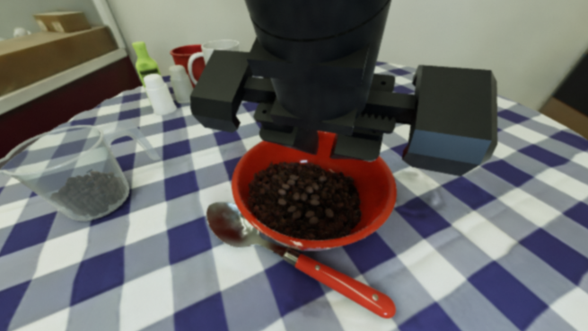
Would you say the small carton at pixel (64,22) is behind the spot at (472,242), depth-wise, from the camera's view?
Yes
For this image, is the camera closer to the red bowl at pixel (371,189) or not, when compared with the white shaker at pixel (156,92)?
Yes
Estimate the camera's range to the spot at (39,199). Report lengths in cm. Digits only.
27.3
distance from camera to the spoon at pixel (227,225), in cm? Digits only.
24.0
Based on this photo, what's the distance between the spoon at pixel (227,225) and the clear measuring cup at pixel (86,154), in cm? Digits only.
15.5
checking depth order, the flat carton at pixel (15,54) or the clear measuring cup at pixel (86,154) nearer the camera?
clear measuring cup
